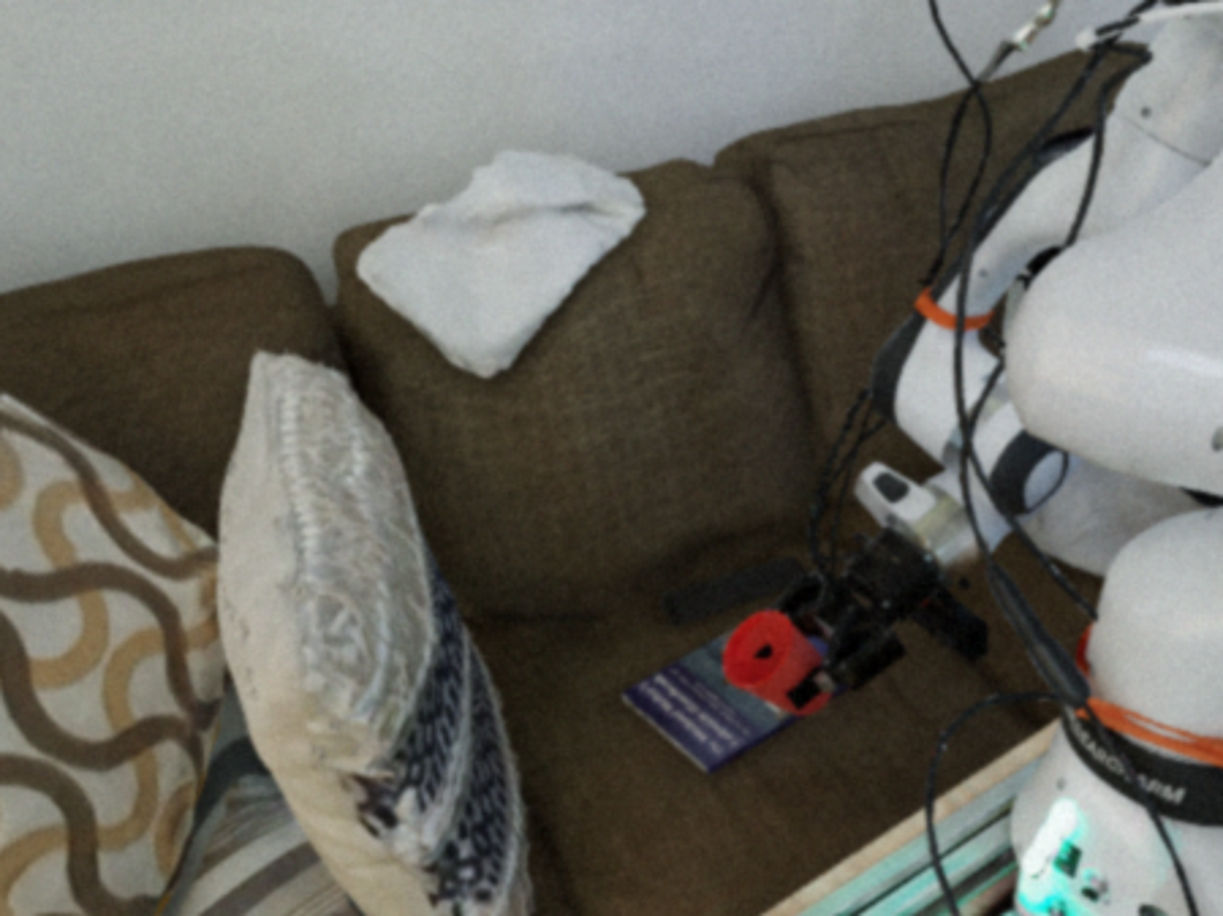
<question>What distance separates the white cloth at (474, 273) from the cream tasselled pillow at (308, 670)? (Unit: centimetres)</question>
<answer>65.9cm</answer>
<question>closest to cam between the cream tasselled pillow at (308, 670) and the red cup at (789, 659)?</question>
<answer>the cream tasselled pillow</answer>
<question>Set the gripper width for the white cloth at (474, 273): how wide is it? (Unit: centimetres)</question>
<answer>16.9cm</answer>
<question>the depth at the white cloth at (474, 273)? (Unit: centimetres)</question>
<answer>122.5cm</answer>
